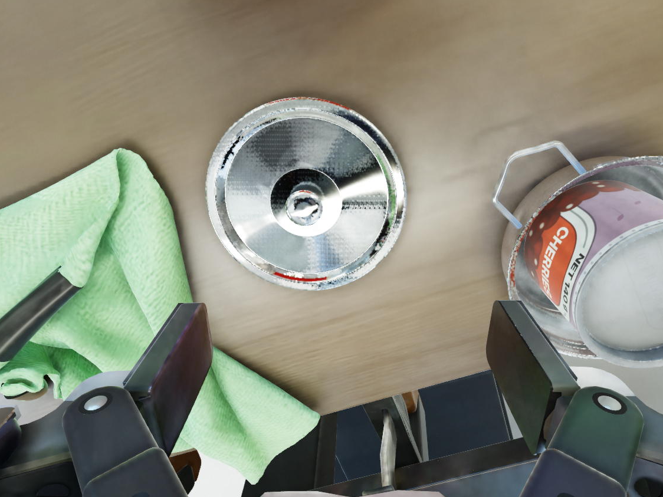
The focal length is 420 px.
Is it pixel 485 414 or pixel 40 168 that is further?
pixel 485 414

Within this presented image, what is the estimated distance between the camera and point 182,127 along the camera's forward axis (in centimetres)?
19.8

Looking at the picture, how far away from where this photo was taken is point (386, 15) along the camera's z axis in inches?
6.83

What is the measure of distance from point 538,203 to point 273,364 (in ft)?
0.556

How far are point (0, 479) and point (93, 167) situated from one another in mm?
151

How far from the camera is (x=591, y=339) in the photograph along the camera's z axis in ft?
0.547

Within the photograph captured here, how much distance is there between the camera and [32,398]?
25.3 centimetres

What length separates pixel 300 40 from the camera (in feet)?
0.589

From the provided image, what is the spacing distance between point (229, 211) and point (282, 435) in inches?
5.39

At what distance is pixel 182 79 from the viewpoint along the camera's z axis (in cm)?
18.9

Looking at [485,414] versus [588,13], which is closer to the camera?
[588,13]

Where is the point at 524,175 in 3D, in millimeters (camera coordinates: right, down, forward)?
(93, -35, 198)

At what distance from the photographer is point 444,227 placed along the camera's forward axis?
211 millimetres

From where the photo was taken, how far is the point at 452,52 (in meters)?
0.178

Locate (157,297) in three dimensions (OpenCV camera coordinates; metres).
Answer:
(-0.086, 0.024, 0.213)

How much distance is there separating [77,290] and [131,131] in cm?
8.1

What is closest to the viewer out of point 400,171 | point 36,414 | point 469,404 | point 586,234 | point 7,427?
point 7,427
